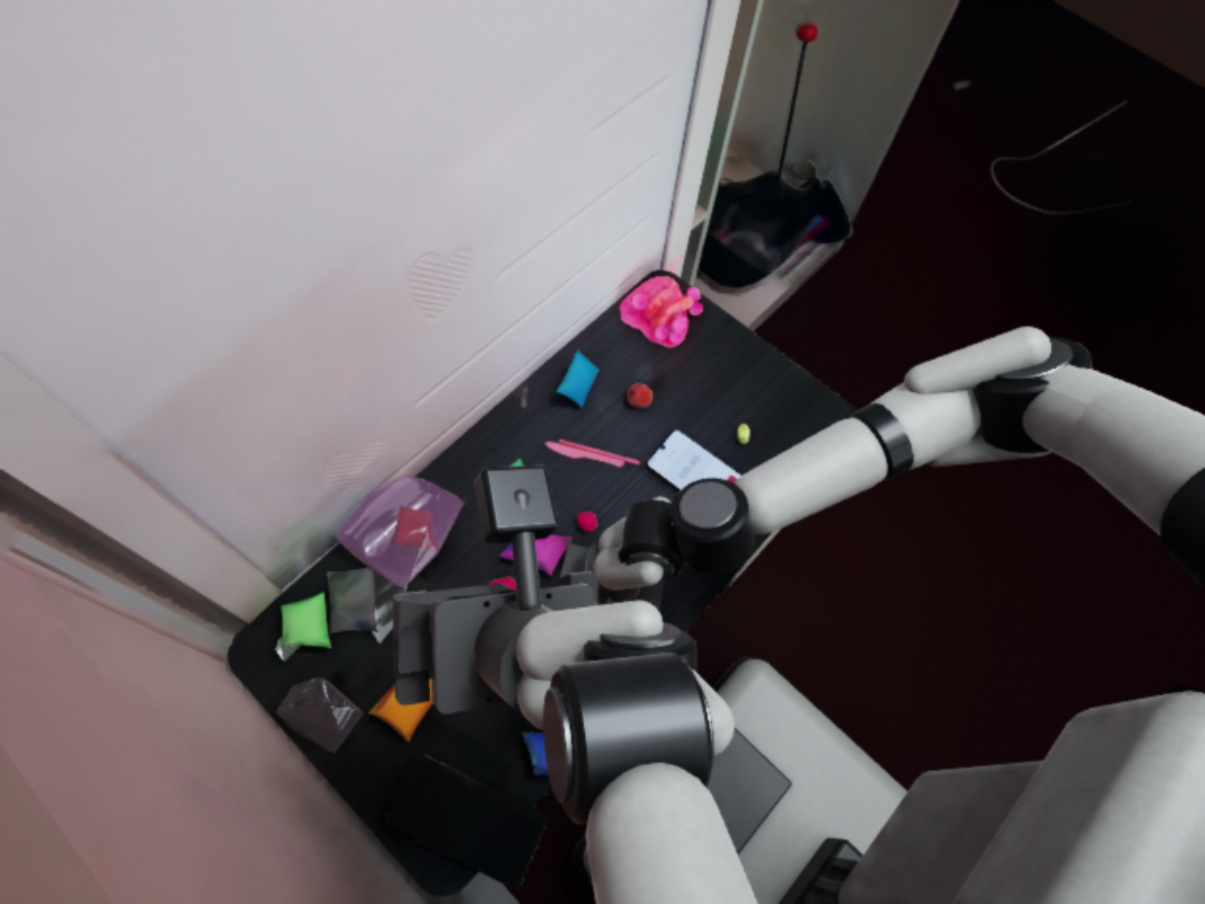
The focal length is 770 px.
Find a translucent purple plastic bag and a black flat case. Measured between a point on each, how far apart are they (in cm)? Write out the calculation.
Translucent purple plastic bag: at (378, 535), depth ≈ 90.2 cm
Black flat case: at (490, 829), depth ≈ 80.8 cm
Difference in the image plane ≈ 33.0 cm
Depth difference = 90.2 − 80.8 = 9.4 cm
Distance = √(difference in the image plane² + depth difference²) = √(33.0² + 9.4²) = 34.3 cm
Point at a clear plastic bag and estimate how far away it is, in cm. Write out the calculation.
Position in the image: (333, 711)
Edge pixels: (290, 690), (348, 734)
Apparent size = √((348 − 290)² + (734 − 690)²) = 73 px
Real size ≈ 7.9 cm
Depth = focal length × real size ÷ apparent size = 770 × 7.9 ÷ 73 = 83.3 cm
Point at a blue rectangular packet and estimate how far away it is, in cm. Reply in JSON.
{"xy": [581, 383], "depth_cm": 101.4}
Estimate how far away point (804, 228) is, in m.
1.809
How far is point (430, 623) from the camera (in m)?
0.454
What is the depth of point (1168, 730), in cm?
42.2
